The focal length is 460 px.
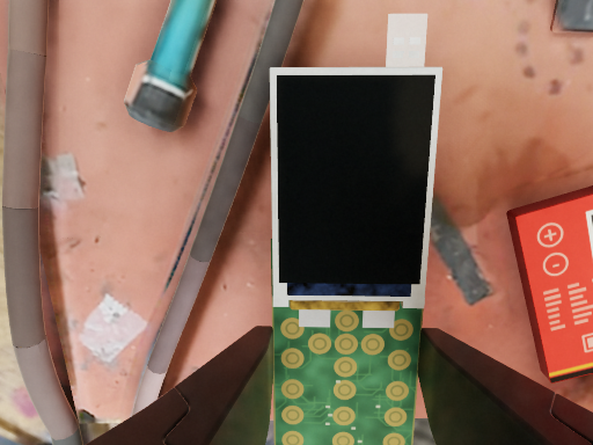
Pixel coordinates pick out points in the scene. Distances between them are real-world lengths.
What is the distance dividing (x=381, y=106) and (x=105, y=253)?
0.087 m

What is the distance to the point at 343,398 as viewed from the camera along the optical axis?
0.107m

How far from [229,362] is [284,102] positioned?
49mm

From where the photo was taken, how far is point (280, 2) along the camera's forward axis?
0.313 feet

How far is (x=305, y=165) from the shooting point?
9.0cm

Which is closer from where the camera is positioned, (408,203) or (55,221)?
(408,203)

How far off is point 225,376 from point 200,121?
0.068 metres

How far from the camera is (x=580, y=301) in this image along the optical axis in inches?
4.91

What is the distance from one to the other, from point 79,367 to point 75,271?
3.1cm

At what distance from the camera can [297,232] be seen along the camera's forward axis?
0.094 m

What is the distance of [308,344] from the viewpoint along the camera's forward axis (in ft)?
0.339

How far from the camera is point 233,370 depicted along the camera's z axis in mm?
78

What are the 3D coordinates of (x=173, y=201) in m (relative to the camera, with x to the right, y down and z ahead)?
(-0.033, -0.006, 0.125)

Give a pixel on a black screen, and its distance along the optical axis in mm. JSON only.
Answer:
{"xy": [332, 143], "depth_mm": 89}

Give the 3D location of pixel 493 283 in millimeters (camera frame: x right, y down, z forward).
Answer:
(56, 17, 130)

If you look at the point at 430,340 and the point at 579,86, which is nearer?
the point at 430,340

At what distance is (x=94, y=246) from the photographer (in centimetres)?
12.8
